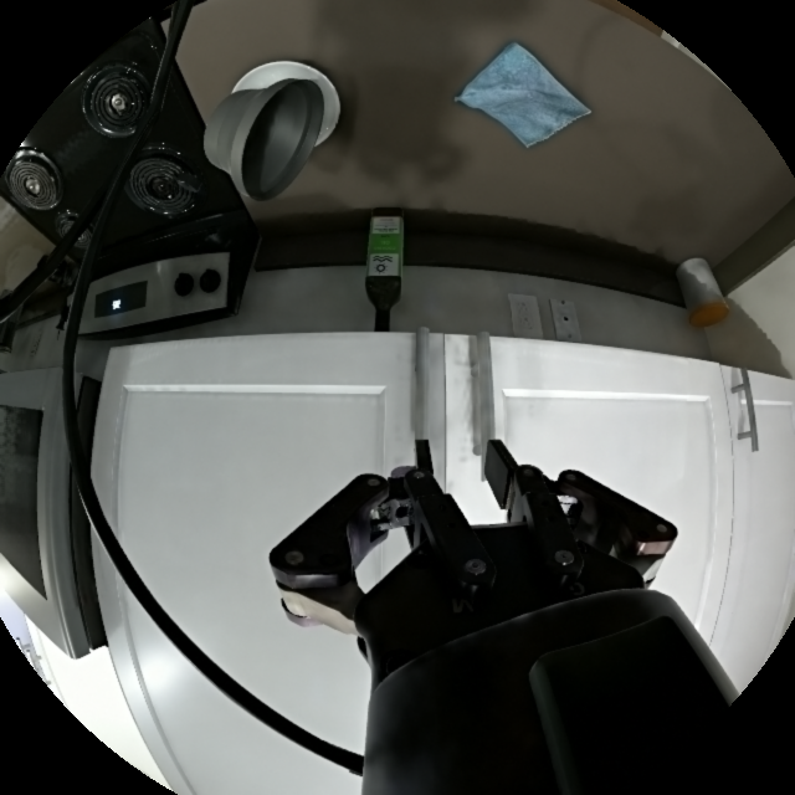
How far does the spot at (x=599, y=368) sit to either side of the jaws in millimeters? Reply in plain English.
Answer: Measured sideways from the fingers, the position of the spot at (x=599, y=368) is 188 millimeters right.
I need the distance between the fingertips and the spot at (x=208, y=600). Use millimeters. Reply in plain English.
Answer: The spot at (x=208, y=600) lies roughly 307 millimeters from the fingertips.
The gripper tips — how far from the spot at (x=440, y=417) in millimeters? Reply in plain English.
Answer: From the end effector fingertips to the spot at (x=440, y=417) it is 112 millimeters.
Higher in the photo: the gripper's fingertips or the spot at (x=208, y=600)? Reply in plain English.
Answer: In the photo, the gripper's fingertips appear higher than the spot at (x=208, y=600).
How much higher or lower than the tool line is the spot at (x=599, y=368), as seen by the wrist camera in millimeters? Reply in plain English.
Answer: The TCP, moving up or down in the tool frame to center on the spot at (x=599, y=368), needs to go 27 millimeters up.
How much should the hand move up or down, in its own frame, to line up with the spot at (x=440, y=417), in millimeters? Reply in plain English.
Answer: For the arm to point straight at the spot at (x=440, y=417), its up/down shift in the gripper frame is 18 millimeters down.
